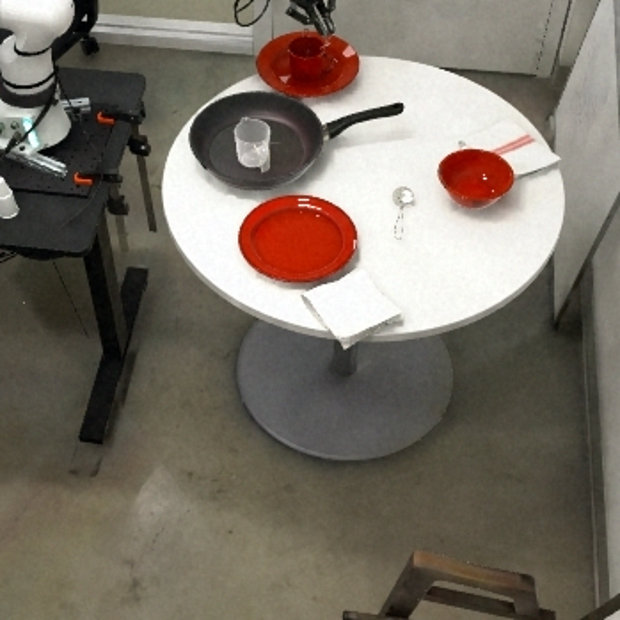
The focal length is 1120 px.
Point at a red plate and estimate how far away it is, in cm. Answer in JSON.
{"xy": [281, 237], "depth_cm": 244.7}
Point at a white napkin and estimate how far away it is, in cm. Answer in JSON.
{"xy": [365, 310], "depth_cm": 228.6}
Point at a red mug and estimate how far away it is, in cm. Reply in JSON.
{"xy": [304, 70], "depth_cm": 275.1}
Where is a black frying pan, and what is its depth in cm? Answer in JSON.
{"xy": [288, 118], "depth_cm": 268.2}
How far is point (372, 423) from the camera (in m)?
2.99
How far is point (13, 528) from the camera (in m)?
2.84
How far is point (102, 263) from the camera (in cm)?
277.9
